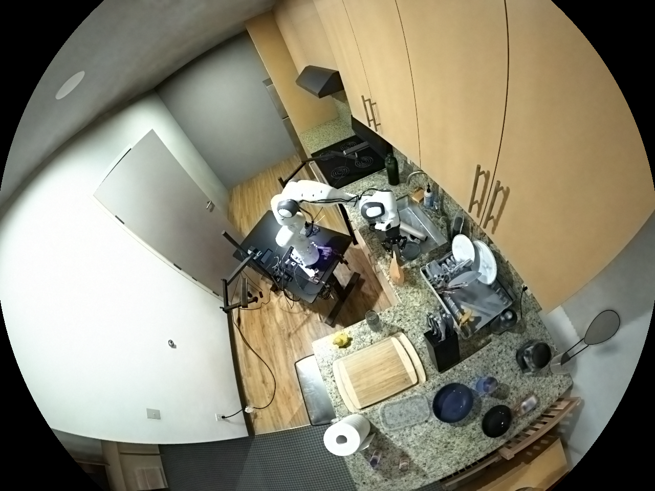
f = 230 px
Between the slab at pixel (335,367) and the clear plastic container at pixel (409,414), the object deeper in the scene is the slab.
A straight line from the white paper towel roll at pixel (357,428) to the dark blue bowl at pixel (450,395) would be 18.5in long.
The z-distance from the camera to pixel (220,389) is 65.5in.
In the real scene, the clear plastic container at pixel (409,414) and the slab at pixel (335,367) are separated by 18.5in, point to point.
